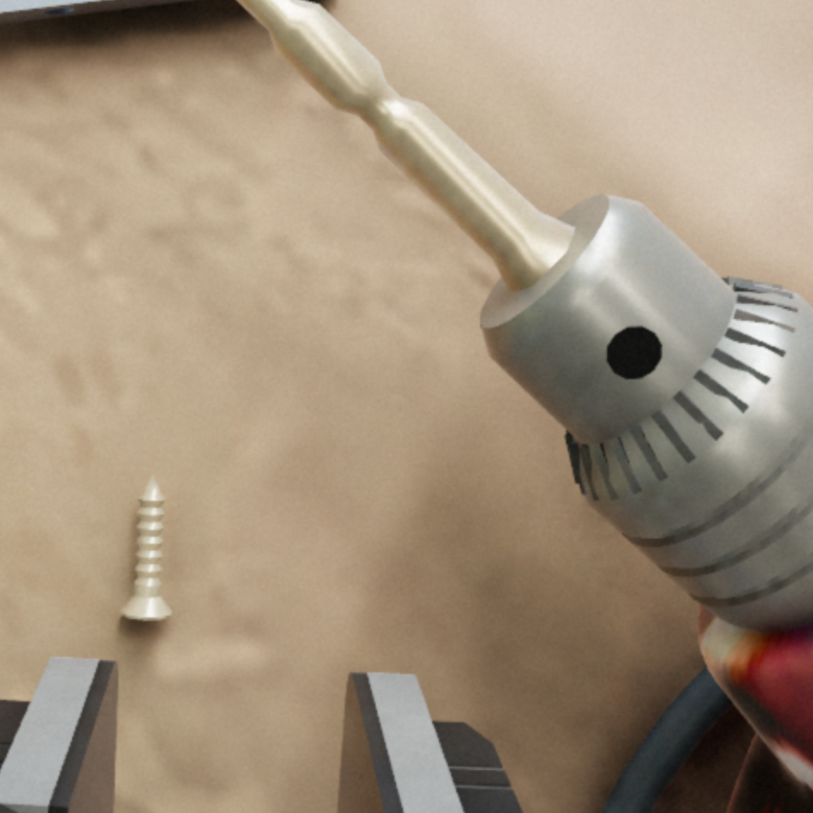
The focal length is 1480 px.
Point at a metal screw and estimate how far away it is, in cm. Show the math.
Location: (151, 517)
Edges: (145, 488), (145, 620)
Size in the image = 620 - 488 = 132 px
Real size ≈ 1.7 cm
Distance from the camera = focal length * real size / size in the image = 1480 * 1.7 / 132 = 19.1 cm
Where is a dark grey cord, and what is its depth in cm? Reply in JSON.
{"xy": [632, 800], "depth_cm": 20.3}
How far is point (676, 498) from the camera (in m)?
0.145
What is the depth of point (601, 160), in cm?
18.9
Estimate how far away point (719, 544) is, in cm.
14.7
